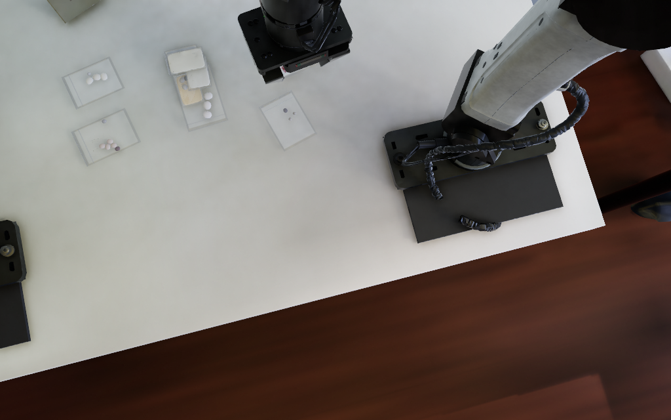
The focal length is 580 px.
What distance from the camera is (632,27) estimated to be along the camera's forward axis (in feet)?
1.073

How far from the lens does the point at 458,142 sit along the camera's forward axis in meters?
0.576

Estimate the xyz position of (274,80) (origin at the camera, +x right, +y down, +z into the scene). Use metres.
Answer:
(-0.063, -0.134, 0.604)

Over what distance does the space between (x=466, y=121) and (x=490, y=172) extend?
150mm

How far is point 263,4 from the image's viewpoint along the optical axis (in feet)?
1.711

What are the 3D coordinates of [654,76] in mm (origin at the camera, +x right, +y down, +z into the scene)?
(850, -356, 1554)

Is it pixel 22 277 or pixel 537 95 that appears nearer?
pixel 537 95

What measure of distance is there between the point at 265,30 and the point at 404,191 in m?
0.239

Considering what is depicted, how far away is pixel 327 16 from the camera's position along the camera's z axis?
58.8 cm

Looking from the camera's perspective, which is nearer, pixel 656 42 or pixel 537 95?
pixel 656 42

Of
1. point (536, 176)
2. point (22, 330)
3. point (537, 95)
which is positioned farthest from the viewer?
point (536, 176)

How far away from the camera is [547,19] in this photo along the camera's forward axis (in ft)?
1.266

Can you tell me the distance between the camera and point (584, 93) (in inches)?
19.94

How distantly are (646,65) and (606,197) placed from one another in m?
0.462

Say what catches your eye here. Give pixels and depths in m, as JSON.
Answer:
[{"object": "clear packet", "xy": [94, 146], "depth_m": 0.670}, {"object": "small white block", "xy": [189, 62], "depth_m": 0.679}]

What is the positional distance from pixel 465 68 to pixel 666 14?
27.5 cm

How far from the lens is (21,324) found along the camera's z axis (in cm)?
62.9

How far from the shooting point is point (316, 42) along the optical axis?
51.6 cm
